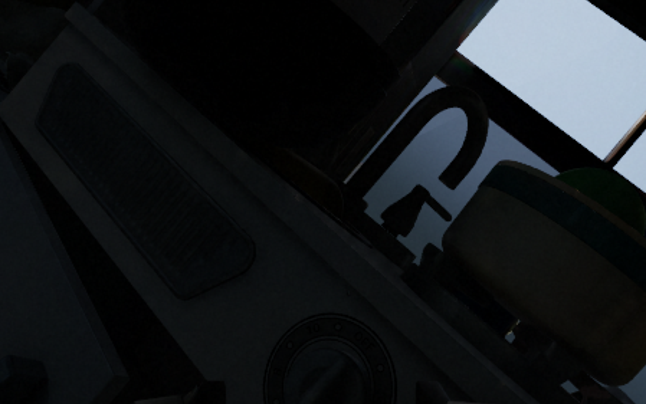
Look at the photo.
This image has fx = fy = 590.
the spot at x=607, y=184 farther than the white pot located at x=573, y=282 by	6 centimeters
the spot at x=104, y=104 farther than the spot at x=613, y=322 by	8 centimeters
the black bowl located at x=317, y=94 farther than the spot at x=363, y=299 by	4 centimeters
the spot at x=49, y=337 camera depth	26 centimeters
